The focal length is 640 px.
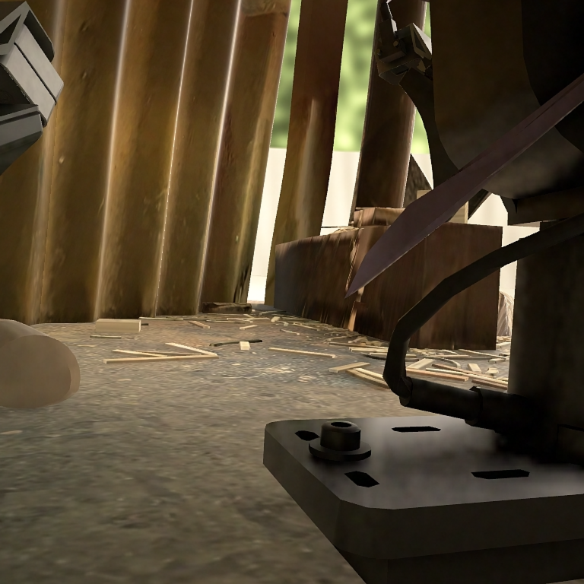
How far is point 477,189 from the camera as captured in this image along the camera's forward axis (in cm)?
13.3

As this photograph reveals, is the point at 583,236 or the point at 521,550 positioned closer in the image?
the point at 521,550

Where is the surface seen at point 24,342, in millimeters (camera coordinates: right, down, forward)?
(-111, 21, 264)

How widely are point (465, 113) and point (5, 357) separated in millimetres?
201

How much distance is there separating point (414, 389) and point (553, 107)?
0.077 meters

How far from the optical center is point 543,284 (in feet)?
0.570

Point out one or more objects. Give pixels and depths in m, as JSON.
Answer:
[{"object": "small wooden block", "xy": [131, 323], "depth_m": 0.543}]

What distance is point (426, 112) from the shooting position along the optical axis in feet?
1.692

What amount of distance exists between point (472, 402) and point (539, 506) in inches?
1.60

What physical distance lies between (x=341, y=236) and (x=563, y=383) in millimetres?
526

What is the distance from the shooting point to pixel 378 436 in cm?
17.8

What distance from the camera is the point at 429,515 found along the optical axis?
5.01 inches

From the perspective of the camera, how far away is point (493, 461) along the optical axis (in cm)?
16.0

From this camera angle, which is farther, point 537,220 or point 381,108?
point 381,108

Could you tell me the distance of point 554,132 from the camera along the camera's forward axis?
5.84 inches

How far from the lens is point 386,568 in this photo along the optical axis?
0.128 metres

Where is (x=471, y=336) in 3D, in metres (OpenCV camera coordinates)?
(0.153, 0.038, 0.542)

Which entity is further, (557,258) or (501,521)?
(557,258)
